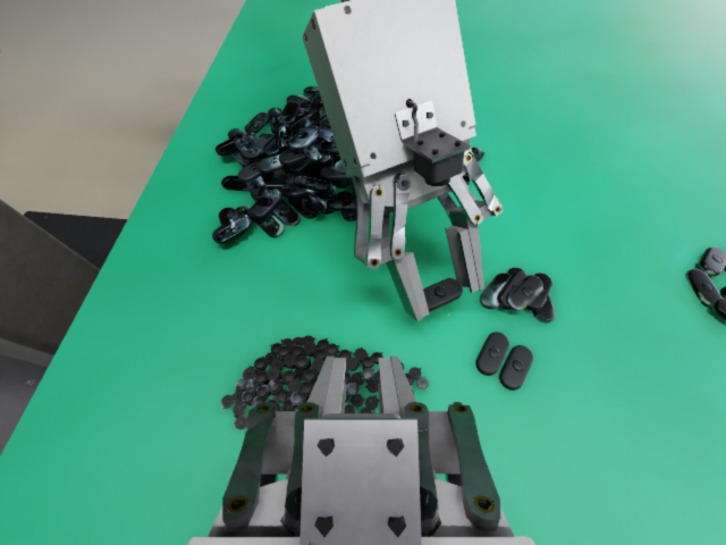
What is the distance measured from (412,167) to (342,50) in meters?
0.08

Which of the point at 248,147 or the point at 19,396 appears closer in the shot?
the point at 248,147

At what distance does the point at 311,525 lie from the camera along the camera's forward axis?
7.6 centimetres

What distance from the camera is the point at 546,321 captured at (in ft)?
1.10

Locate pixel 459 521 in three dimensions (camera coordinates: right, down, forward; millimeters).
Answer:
(29, 74, 100)

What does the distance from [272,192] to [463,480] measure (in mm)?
357

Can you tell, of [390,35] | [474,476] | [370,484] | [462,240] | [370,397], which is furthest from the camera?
[370,397]

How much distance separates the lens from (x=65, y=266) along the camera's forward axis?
0.47 metres

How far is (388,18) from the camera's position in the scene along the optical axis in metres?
0.20

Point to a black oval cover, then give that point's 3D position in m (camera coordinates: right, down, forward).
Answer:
(512, 384), at (0.134, 0.101, 0.304)

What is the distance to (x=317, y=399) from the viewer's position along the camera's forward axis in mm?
164

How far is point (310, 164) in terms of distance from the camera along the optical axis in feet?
1.34

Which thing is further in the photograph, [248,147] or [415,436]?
[248,147]

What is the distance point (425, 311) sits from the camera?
0.902 feet

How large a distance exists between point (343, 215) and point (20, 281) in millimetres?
407

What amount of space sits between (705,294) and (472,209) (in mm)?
290

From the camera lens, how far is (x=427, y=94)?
0.22 meters

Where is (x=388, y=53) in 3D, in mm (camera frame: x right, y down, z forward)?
(15, -132, 203)
